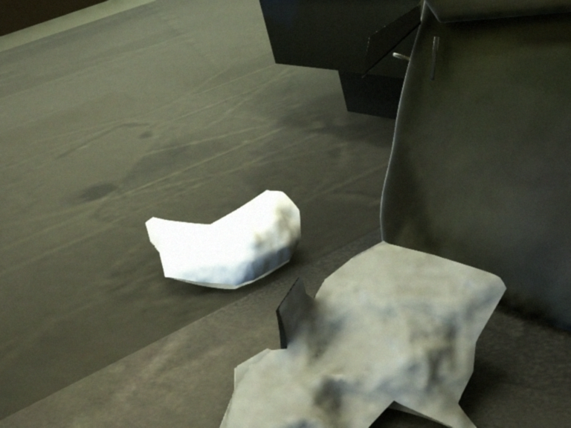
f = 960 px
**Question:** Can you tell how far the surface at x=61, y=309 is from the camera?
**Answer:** 95.5 cm

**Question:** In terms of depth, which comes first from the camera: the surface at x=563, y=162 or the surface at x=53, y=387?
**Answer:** The surface at x=563, y=162

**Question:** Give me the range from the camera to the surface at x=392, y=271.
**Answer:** 67.4 cm

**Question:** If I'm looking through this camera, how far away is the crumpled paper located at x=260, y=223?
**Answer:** 88.7 cm

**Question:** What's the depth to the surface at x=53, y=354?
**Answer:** 86.4 cm

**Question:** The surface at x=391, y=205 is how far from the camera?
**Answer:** 83.2 cm

